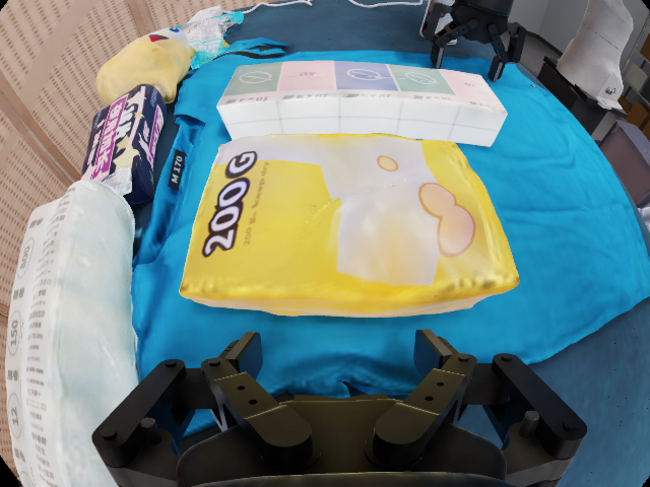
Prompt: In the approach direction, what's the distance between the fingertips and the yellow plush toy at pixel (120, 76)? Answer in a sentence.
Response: Moving straight along its axis, the tool tip reaches the level of the yellow plush toy after 7.7 centimeters.

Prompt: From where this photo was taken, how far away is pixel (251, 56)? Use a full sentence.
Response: The distance from the camera to pixel (251, 56) comes out to 33.8 centimeters.

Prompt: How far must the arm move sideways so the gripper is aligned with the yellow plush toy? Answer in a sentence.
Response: Seen from the wrist camera, the yellow plush toy is offset from the fingertips by 25.2 centimeters left.

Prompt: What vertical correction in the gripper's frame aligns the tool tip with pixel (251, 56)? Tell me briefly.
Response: Move 32.8 centimeters up.

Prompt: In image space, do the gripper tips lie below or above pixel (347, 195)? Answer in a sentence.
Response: In the image, the gripper tips are below pixel (347, 195).

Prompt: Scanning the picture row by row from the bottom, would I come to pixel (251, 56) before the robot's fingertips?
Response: No.

